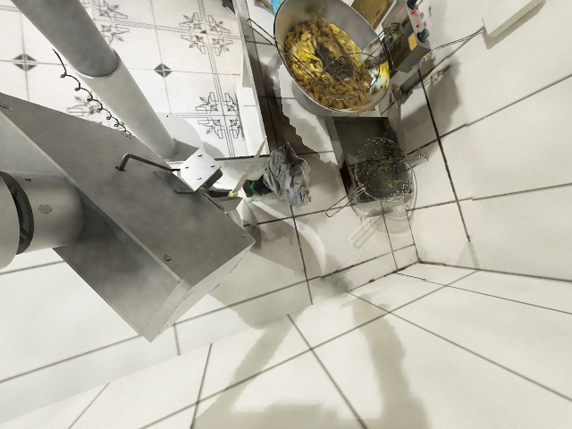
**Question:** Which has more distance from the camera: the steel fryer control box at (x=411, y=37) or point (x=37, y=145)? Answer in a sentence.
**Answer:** It's the steel fryer control box at (x=411, y=37).

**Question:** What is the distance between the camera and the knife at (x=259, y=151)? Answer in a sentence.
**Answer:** It's about 8.9 in away.

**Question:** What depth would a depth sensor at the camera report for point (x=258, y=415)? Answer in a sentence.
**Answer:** The camera is 14.2 in from point (x=258, y=415).

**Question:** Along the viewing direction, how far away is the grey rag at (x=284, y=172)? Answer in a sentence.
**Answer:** It's about 30.8 in away.

